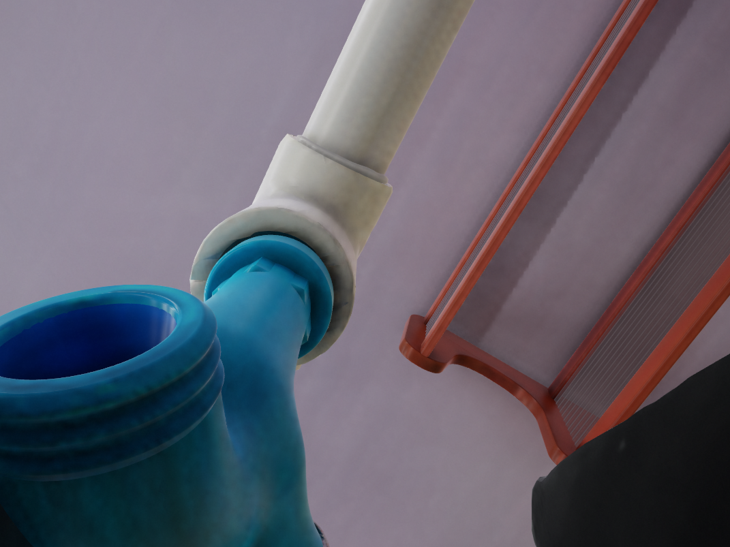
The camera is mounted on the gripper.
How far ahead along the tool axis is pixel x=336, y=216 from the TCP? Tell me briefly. About 66 millimeters.
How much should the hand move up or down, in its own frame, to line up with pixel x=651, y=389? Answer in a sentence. The gripper should go 109 millimeters down.
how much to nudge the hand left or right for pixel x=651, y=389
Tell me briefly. Estimate: 238 millimeters right.
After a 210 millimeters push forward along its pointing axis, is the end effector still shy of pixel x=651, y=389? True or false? true
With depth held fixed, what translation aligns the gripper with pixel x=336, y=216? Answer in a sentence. Translate 8 millimeters right and 32 millimeters up.
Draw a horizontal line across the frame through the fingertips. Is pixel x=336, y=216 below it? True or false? False.
